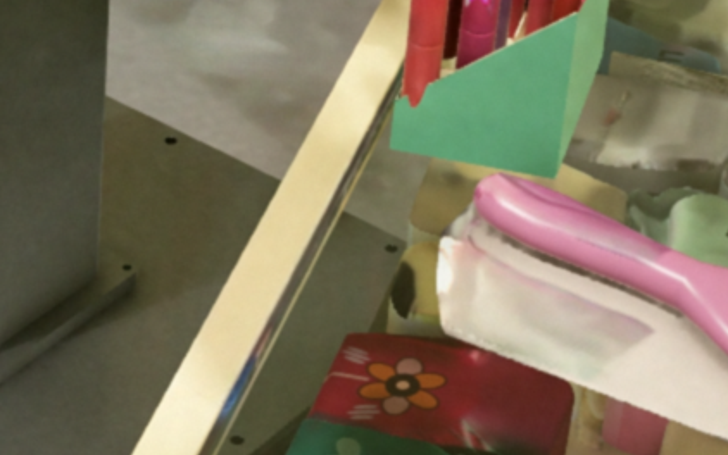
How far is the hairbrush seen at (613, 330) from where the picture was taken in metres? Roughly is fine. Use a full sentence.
Measured from the camera, the hairbrush seen at (613, 330) is 1.3 m away.
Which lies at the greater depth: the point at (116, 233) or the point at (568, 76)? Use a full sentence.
Ranking the point at (116, 233) and the point at (568, 76) by depth, the farther comes out as the point at (116, 233).
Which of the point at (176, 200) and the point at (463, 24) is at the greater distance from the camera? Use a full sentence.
Between the point at (176, 200) and the point at (463, 24), the greater distance from the camera belongs to the point at (176, 200).
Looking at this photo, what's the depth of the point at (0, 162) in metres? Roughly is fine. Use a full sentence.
Along the camera's viewing axis, the point at (0, 162) is 1.9 m out.
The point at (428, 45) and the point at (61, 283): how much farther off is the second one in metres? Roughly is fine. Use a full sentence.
The extra depth of the point at (61, 283) over the point at (428, 45) is 0.7 m.
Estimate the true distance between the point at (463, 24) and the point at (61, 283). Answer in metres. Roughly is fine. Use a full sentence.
The distance separating the point at (463, 24) and the point at (61, 283) is roughly 0.7 m.
